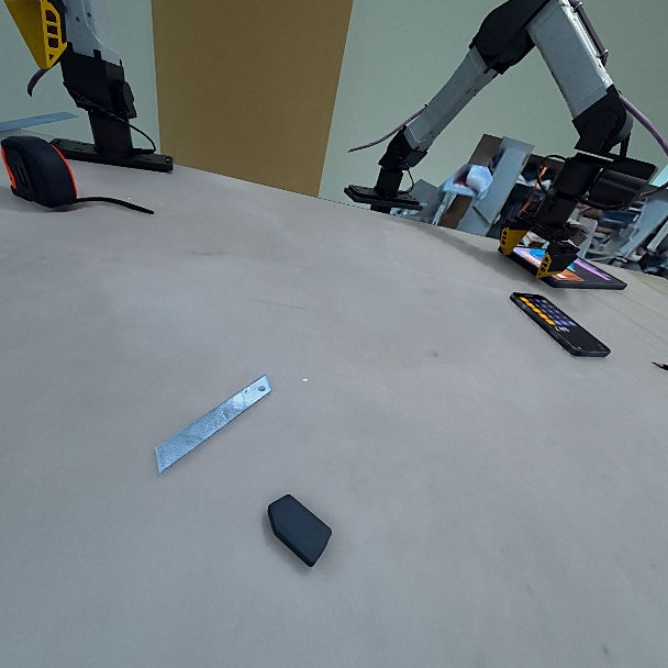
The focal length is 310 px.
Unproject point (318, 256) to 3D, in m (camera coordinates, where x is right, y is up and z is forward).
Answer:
(-0.025, 0.123, 0.501)

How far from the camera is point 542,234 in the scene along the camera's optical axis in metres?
0.597

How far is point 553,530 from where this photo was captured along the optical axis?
23.0cm

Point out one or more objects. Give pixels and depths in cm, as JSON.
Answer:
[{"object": "black smartphone", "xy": [561, 331], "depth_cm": 46.8}, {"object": "black tablet", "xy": [602, 280], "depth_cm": 70.3}, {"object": "small black block", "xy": [314, 537], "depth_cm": 18.2}]

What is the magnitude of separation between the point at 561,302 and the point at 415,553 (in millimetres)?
575

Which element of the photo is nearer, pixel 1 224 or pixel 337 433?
pixel 337 433

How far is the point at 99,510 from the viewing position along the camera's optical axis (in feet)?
0.581

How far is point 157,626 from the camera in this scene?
5.77 inches

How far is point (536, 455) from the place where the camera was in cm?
28.3

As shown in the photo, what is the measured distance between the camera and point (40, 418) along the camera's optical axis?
210 mm

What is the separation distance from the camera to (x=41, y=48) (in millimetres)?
365

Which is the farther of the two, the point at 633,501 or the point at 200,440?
the point at 633,501

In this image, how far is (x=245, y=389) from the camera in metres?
0.263

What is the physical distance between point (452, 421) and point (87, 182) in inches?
25.63

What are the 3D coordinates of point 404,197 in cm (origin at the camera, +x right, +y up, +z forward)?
(19.9, 38.3, 88.4)

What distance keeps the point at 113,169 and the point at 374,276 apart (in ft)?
1.734

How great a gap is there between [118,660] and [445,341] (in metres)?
0.377

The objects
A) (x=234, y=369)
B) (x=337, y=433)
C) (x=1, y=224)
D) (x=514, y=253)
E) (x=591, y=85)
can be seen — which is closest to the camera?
(x=337, y=433)
